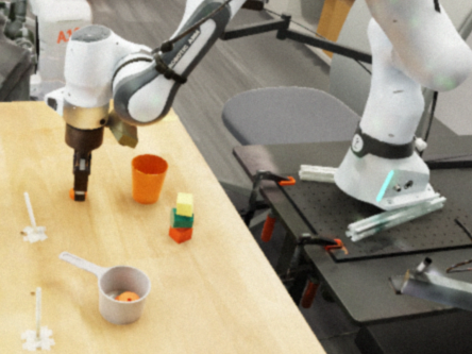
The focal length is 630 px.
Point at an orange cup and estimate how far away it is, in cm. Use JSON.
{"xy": [151, 169], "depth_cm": 132.2}
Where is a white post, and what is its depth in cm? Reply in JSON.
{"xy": [33, 337], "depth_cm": 97.3}
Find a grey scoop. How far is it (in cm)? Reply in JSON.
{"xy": [138, 282], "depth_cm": 105.7}
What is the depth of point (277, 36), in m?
1.707
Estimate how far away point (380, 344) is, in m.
1.891
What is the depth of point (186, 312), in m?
1.063
